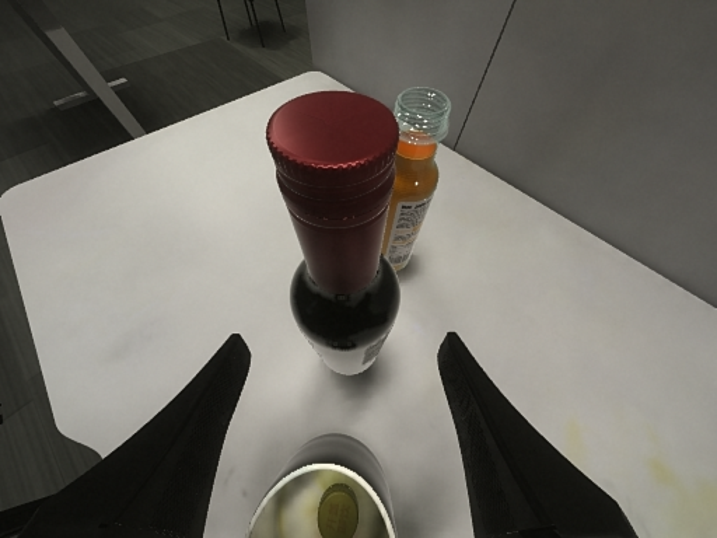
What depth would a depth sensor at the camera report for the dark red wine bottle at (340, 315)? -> 10.5 centimetres
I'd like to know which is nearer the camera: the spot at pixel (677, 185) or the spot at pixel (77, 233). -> The spot at pixel (677, 185)
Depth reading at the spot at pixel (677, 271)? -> 29.6 centimetres
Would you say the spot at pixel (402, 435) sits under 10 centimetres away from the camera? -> No
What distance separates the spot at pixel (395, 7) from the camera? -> 35.8 centimetres
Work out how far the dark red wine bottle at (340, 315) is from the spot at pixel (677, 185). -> 39.2 centimetres
